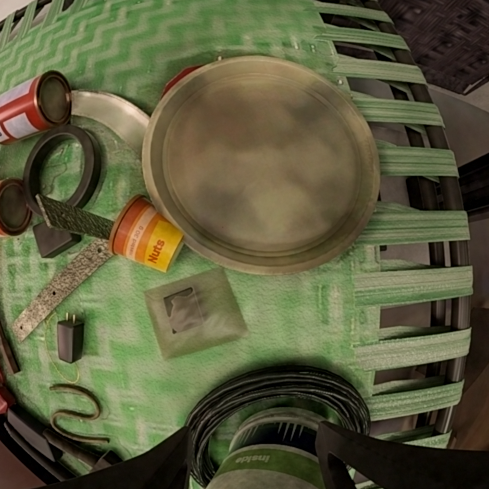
<question>The small black plug at (67,347) - right of the hand or not? Return a boolean.</question>
<answer>False</answer>
<question>In gripper-forward terms, how far away is the small translucent packet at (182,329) from the tips?</question>
<answer>Something like 0.138 m.</answer>
<question>How big is the gap between the gripper tips and the dark grey ring clamp at (30,169)?</question>
<answer>Roughly 0.334 m.</answer>
<question>how far do I still have to push forward to be even with the small black plug at (67,347)</question>
<answer>0.132 m more.</answer>
<question>Estimate the left/right move needed to align the gripper with the black wire coil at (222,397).</question>
<answer>About 0.017 m to the left, I think.</answer>
